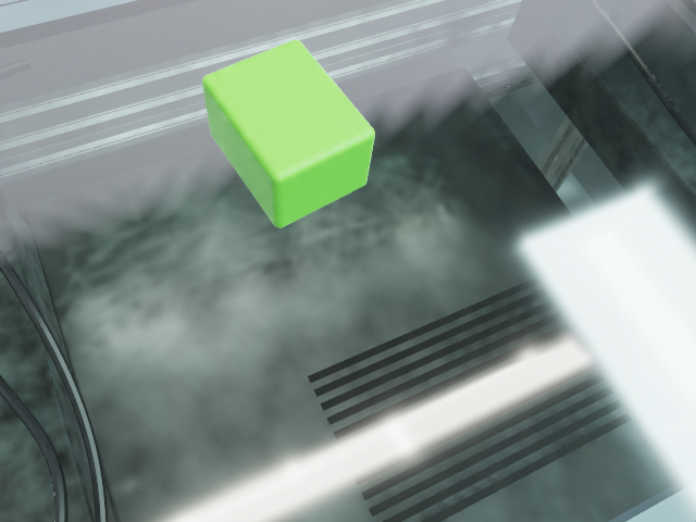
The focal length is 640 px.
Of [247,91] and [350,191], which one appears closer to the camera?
[247,91]

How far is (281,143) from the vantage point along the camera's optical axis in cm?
23.6

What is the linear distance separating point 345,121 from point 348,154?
1.3cm

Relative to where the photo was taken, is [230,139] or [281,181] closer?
[281,181]

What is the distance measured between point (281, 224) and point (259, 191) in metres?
0.015

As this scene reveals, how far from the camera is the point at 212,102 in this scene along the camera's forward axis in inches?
9.84

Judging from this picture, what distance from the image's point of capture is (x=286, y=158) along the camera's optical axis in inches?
9.17

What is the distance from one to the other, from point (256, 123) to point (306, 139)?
2.0cm

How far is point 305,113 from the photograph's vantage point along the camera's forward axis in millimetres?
243

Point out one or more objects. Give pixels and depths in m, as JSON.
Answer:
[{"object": "green box", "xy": [286, 159], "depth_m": 0.233}]

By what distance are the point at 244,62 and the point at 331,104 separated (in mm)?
40

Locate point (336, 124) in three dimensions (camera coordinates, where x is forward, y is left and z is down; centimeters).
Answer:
(24.2, 0.4, -5.1)

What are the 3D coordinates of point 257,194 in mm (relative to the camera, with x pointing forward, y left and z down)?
(258, 36, -27)

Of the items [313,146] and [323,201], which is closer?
[313,146]

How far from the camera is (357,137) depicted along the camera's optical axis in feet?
0.788

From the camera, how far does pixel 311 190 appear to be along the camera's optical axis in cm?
24.8

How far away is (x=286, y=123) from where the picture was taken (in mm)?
240

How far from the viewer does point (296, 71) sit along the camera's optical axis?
253 millimetres
